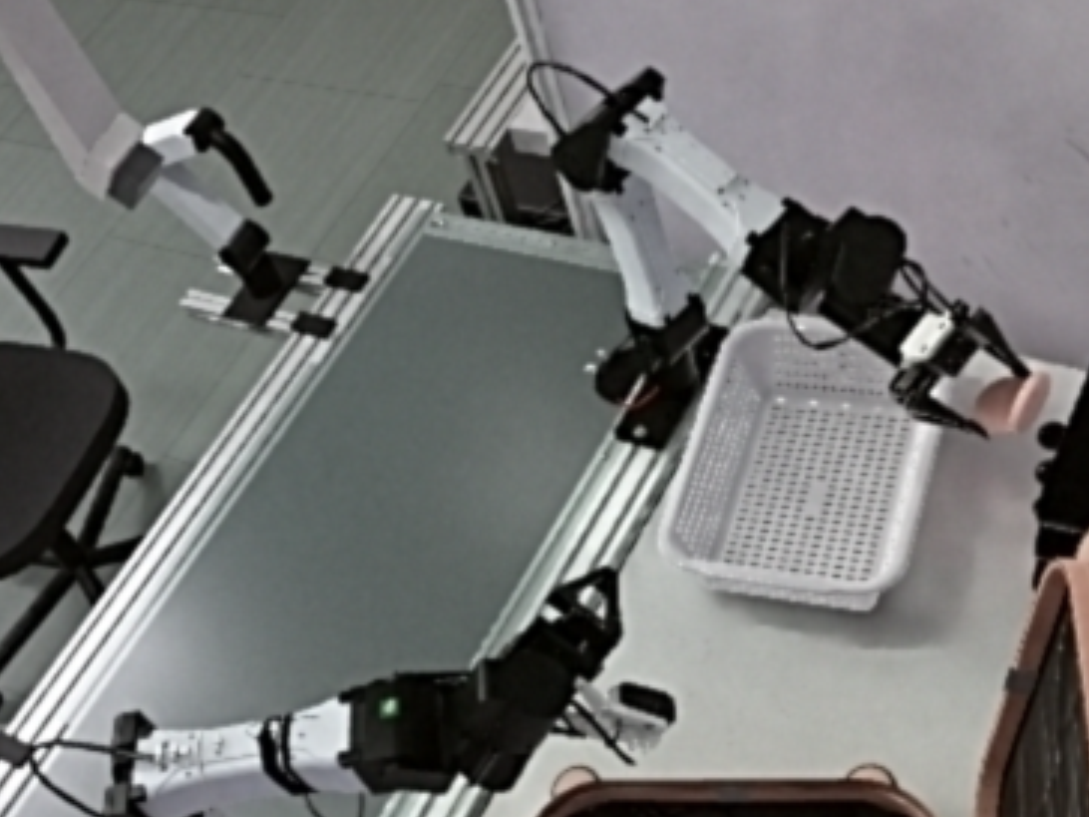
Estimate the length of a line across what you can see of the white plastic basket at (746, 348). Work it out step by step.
Real size ≈ 26.9 cm
Edge pixels: (691, 439), (923, 502)
Size in the image = sqrt((923 - 691)^2 + (502 - 439)^2) = 240 px
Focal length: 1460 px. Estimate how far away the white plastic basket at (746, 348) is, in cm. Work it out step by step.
Depth = focal length * real size / size in the image = 1460 * 26.9 / 240 = 163.6 cm
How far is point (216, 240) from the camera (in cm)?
202.8
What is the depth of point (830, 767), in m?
1.502
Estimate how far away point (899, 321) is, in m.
1.357
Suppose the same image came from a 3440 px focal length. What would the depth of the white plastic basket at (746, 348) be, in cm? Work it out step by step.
Depth = focal length * real size / size in the image = 3440 * 26.9 / 240 = 385.6 cm
